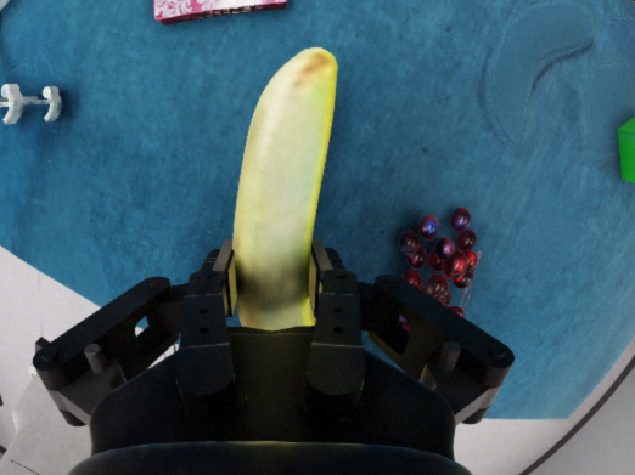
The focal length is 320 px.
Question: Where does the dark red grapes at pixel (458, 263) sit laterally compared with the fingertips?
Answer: 134 mm right

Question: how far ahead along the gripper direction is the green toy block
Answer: 56 mm

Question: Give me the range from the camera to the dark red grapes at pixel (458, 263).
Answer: 205 mm

